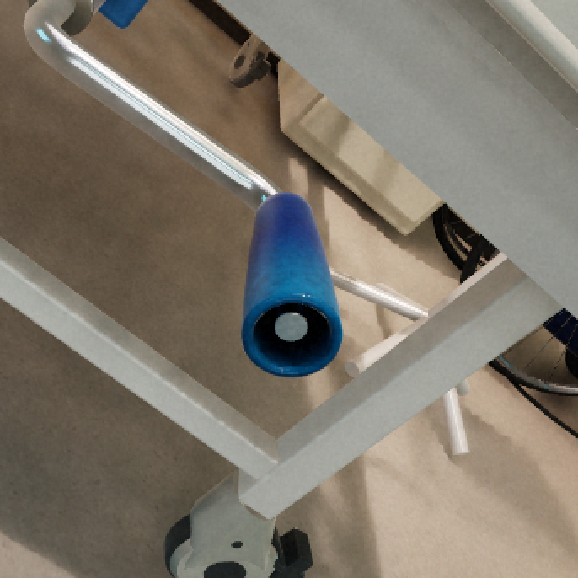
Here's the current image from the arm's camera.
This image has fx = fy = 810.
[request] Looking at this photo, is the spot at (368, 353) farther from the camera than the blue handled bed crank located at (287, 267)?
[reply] Yes.
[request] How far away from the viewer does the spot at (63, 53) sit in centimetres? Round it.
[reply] 25 cm.
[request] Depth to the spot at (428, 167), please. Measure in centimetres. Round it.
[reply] 45 cm.
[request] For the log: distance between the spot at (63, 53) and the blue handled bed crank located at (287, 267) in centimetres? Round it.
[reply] 10 cm.
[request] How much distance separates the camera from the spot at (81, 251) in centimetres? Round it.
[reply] 102 cm.
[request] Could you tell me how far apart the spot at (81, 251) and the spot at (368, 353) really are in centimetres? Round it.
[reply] 55 cm.
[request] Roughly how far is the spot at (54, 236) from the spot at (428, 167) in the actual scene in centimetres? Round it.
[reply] 65 cm.
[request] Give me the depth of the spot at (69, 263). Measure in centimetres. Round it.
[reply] 98 cm.
